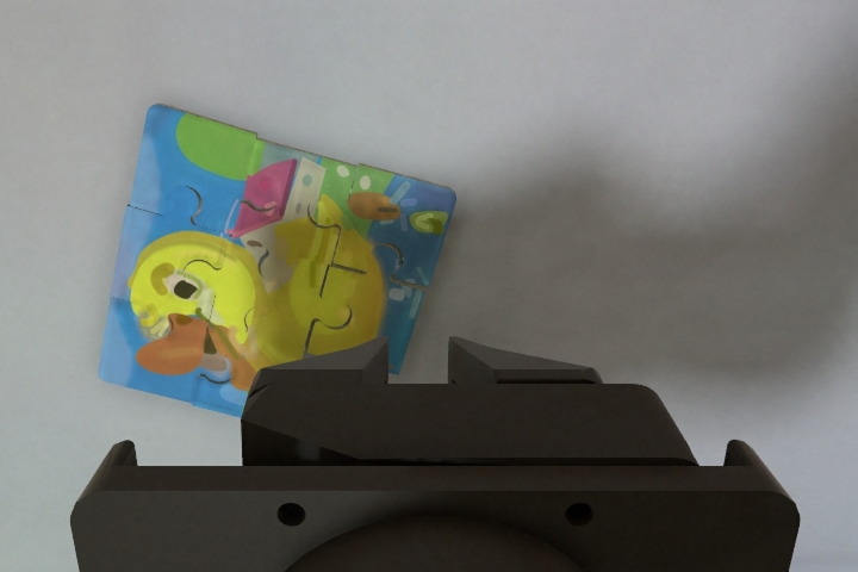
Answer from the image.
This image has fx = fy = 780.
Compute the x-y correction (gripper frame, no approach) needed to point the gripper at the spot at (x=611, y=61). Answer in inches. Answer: right by 2.0 inches / up by 3.0 inches
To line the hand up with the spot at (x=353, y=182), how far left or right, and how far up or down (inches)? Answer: left by 0.7 inches / up by 1.7 inches
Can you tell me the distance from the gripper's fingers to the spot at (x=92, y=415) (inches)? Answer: ~4.4 inches
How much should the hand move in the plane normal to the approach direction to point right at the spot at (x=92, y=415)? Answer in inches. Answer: left by 4.0 inches / down by 1.3 inches
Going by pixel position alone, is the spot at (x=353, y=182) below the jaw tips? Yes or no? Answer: no
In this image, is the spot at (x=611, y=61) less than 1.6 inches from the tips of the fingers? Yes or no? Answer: no
